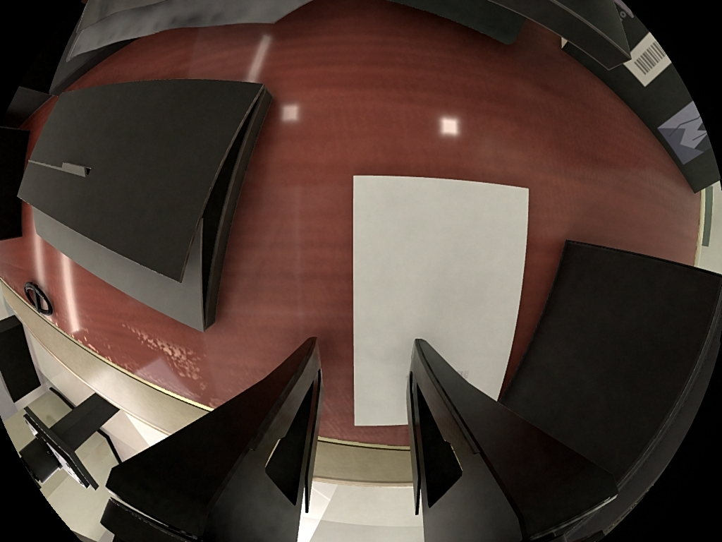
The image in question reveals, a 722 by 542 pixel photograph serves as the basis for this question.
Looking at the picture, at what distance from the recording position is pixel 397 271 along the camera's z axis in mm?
97

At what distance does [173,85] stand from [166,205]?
5.5cm

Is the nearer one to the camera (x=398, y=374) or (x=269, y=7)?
(x=269, y=7)

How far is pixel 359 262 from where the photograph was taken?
9.6cm

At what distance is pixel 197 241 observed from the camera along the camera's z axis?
0.074m

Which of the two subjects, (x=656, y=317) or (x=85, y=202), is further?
(x=85, y=202)

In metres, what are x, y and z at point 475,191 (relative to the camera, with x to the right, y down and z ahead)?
(0.042, -0.029, 0.090)

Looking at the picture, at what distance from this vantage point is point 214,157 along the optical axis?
71 mm

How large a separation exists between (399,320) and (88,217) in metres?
0.134

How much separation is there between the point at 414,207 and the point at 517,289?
2.17 inches

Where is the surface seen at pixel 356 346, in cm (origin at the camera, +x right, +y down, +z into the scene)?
(-0.2, 2.9, 10.2)

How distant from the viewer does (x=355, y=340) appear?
102mm

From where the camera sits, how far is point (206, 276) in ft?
0.319

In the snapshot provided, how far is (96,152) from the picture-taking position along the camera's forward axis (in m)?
0.066

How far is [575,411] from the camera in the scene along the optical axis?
64mm

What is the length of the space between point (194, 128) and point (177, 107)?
0.016m
